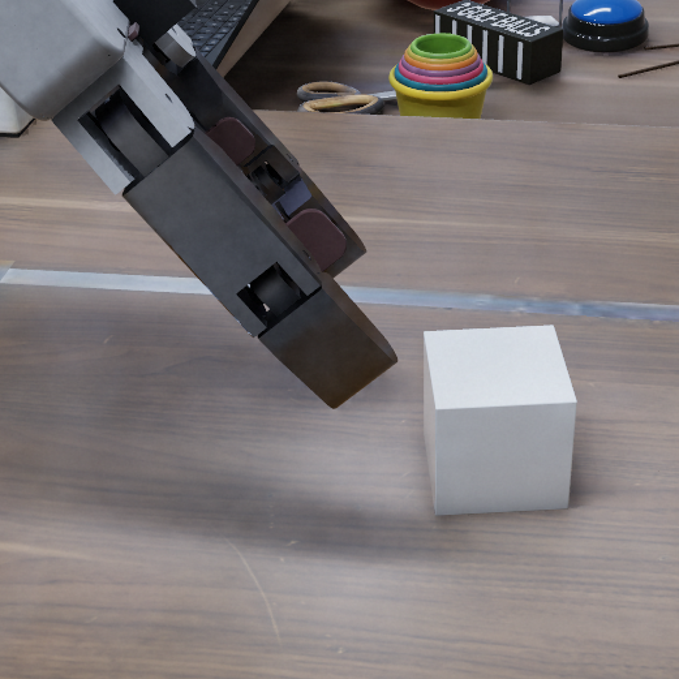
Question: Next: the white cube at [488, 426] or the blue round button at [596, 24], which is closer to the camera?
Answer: The white cube.

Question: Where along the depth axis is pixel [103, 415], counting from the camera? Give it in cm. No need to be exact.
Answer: Around 72 cm.

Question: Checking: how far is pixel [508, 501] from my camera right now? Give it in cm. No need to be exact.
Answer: Around 64 cm.

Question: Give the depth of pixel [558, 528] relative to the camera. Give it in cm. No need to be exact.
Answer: Around 63 cm.

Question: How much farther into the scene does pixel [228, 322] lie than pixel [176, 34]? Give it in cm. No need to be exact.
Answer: Around 21 cm.

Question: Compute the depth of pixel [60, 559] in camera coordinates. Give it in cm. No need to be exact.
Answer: Around 63 cm.

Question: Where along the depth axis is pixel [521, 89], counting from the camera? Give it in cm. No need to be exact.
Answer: Around 120 cm.

